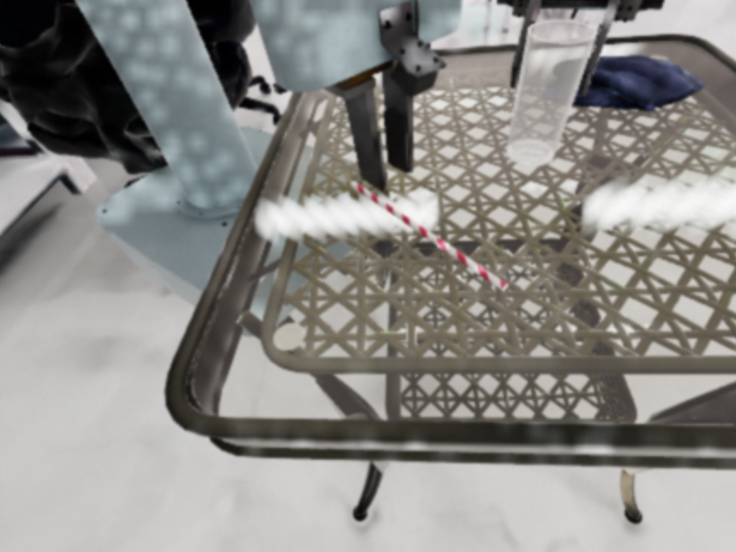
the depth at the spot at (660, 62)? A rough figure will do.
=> Roughly 47 cm from the viewpoint.
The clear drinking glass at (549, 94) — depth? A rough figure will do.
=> Roughly 34 cm from the viewpoint.
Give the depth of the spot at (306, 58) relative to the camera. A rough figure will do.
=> About 22 cm.
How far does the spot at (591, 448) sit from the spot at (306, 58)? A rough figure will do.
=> Best guess: 31 cm.
